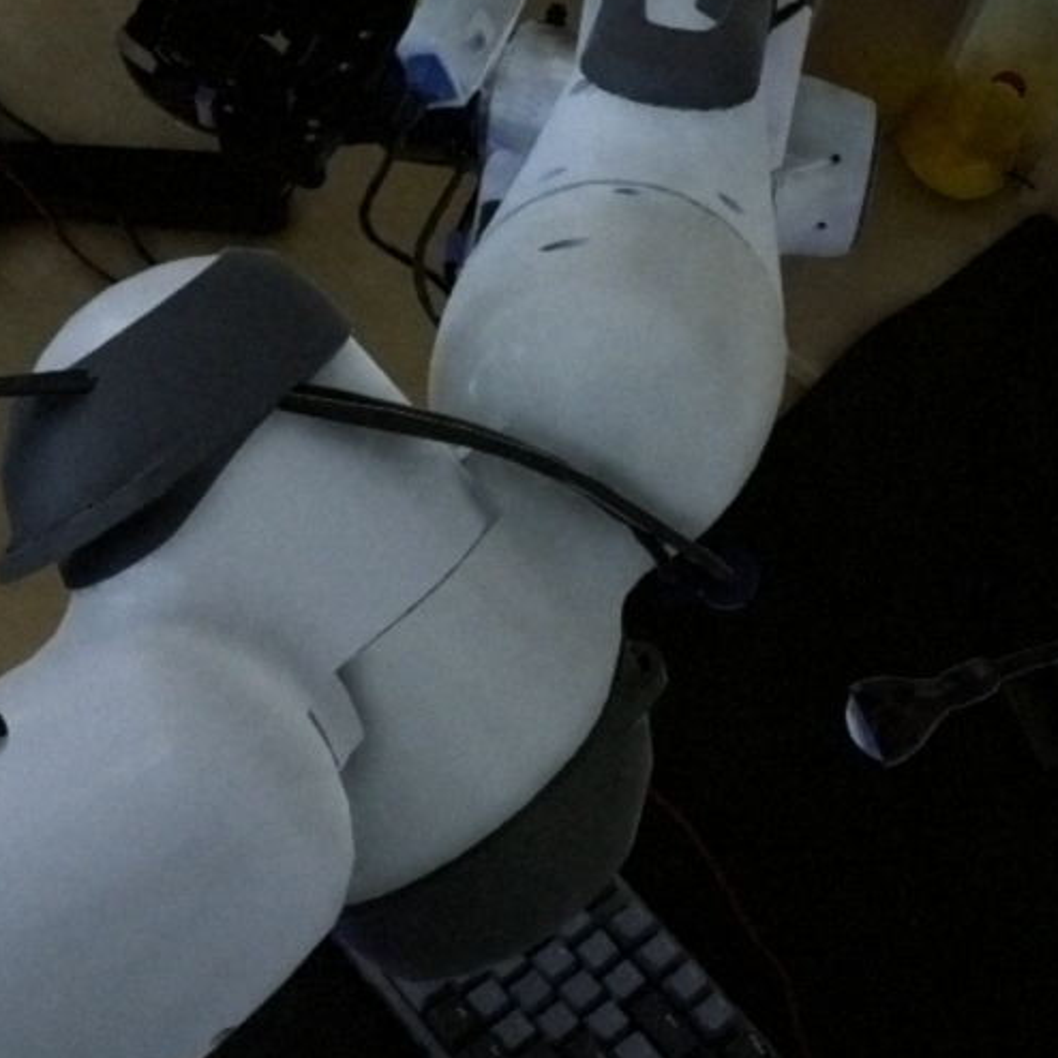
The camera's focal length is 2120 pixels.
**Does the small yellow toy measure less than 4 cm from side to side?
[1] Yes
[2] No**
2

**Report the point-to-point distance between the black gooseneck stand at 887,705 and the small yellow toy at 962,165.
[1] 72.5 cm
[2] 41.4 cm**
1

